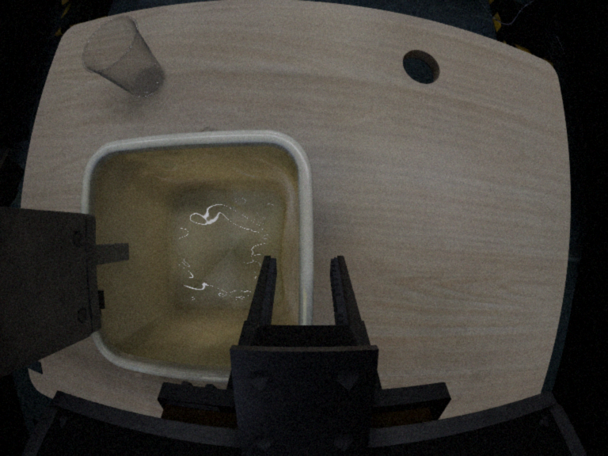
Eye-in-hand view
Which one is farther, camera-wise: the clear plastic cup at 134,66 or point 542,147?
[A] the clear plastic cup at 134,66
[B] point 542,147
B
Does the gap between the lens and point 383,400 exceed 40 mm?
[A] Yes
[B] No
A
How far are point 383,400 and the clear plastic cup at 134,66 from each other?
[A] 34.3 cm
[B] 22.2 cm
A
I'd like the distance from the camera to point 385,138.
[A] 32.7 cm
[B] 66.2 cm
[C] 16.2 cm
A
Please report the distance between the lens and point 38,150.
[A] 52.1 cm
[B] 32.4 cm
B
